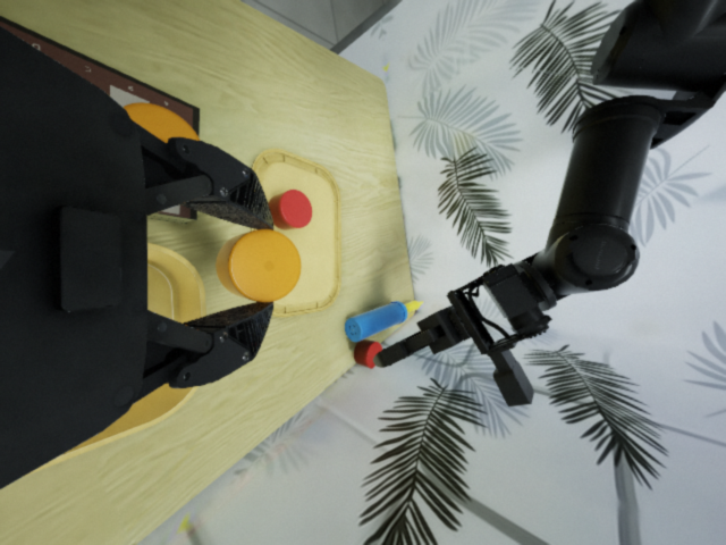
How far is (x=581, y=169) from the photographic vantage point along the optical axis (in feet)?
1.019

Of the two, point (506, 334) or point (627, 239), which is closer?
point (627, 239)

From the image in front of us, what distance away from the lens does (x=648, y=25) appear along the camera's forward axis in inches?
10.15

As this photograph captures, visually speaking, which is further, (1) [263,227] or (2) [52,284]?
(1) [263,227]

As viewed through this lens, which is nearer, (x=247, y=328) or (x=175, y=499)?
(x=247, y=328)

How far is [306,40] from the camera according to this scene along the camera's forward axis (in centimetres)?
41.6

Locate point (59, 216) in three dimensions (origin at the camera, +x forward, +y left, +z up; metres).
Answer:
(0.048, 0.059, 0.011)

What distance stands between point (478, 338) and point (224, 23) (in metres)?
0.539

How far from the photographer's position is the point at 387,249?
23.74 inches

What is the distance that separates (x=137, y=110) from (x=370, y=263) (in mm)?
428

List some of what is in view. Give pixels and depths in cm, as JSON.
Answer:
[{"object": "blue hand pump", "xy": [389, 312], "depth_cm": 53.3}, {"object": "orange cylinder", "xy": [275, 273], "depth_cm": 18.6}, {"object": "red cylinder", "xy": [289, 202], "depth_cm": 34.5}]

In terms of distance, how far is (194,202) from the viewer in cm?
12.3

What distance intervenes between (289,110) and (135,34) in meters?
0.182

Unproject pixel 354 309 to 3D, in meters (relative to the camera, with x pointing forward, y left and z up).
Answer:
(0.514, 0.018, -0.076)

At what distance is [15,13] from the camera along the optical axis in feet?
0.655

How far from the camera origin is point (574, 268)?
0.925 ft

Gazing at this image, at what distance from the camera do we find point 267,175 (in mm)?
358

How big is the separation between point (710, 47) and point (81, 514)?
76.1 centimetres
